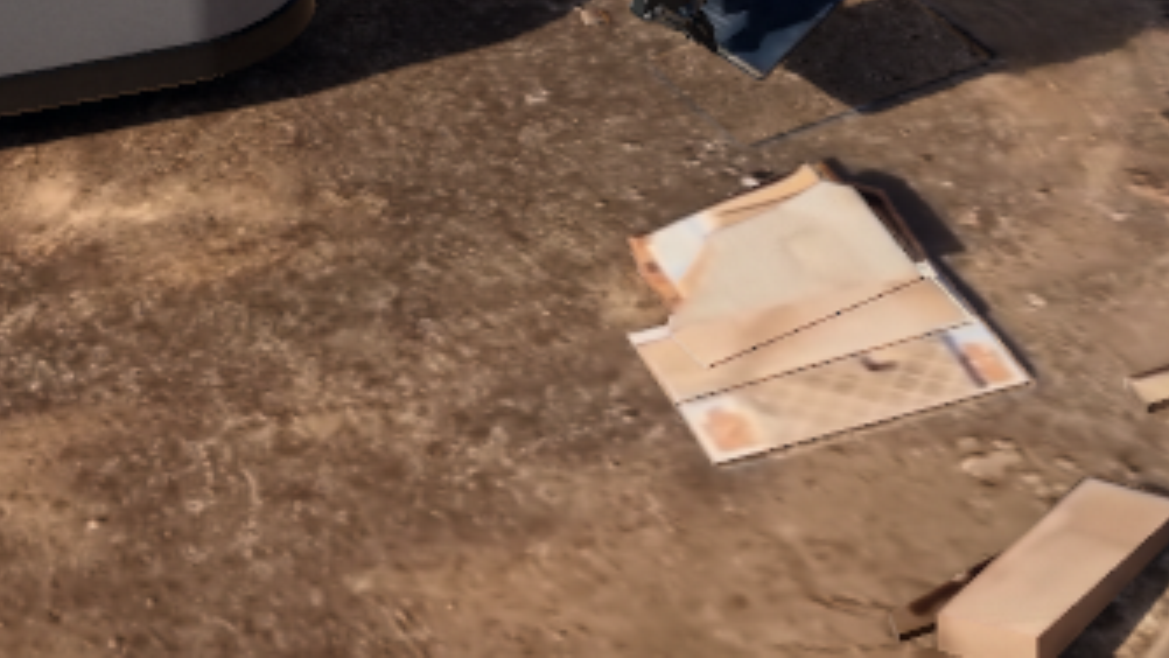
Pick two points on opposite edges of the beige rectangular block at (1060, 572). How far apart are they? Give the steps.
Actual size ≈ 9.9 cm
Edges: (1022, 534), (1100, 612)
Apparent size = √((1100 − 1022)² + (612 − 534)²) = 110 px
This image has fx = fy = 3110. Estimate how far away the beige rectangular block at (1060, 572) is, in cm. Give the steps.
Distance = focal length × actual size ÷ apparent size = 3110 × 9.9 ÷ 110 = 279.9 cm
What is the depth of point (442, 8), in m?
3.595
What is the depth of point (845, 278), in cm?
308.4
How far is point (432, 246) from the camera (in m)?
3.187
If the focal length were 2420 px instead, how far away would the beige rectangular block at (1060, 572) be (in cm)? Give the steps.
Distance = focal length × actual size ÷ apparent size = 2420 × 9.9 ÷ 110 = 217.8 cm
